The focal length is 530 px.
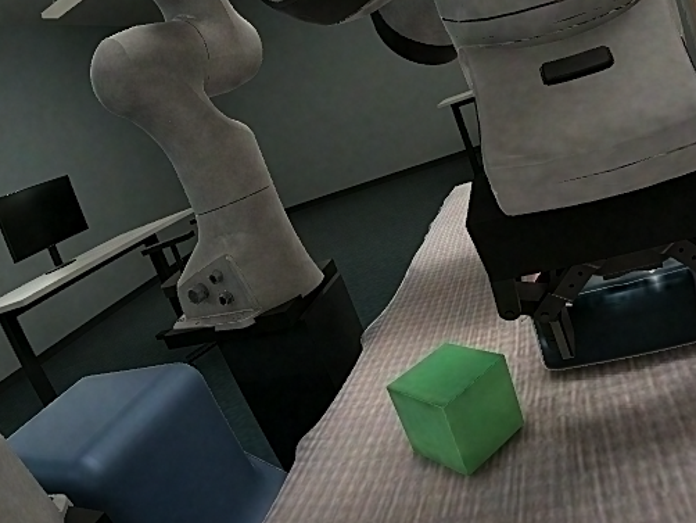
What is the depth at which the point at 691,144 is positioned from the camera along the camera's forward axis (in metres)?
0.109

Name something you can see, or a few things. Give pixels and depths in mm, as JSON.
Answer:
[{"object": "green cube", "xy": [455, 412], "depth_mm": 265}]

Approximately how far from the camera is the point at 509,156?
0.131 m

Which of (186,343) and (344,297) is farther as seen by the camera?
(344,297)

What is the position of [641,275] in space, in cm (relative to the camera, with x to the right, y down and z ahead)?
(17.4, 1.2, 28.4)

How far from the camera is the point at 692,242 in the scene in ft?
0.673

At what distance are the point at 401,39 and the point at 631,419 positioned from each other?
0.379 meters

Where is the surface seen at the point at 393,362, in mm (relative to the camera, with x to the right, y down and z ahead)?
(37, 85, 438)

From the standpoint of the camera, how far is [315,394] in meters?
0.665

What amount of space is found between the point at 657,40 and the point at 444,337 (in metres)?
0.348

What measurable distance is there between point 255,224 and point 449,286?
0.805 ft

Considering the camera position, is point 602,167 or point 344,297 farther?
point 344,297

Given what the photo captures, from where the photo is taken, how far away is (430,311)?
507mm

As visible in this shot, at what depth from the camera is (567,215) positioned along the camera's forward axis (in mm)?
144

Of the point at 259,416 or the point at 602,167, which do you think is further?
the point at 259,416

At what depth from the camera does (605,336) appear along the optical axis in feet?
0.984

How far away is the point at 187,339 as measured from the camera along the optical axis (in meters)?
0.677

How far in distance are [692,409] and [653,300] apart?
72mm
